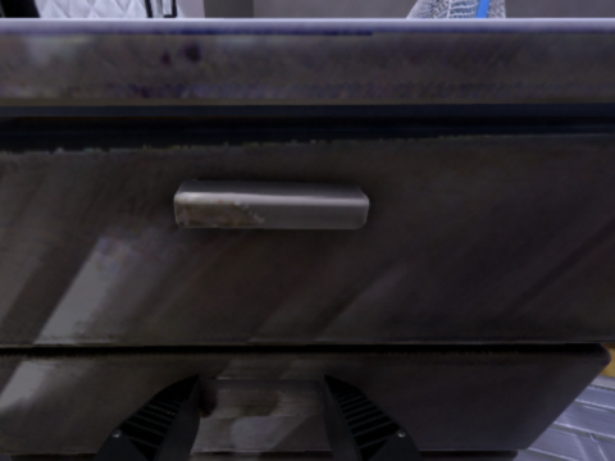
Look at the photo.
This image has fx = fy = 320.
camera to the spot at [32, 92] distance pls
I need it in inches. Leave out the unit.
3
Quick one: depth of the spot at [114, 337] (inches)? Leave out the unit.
5
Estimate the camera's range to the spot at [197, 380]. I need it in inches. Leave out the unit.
6
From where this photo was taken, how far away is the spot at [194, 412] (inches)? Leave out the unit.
6
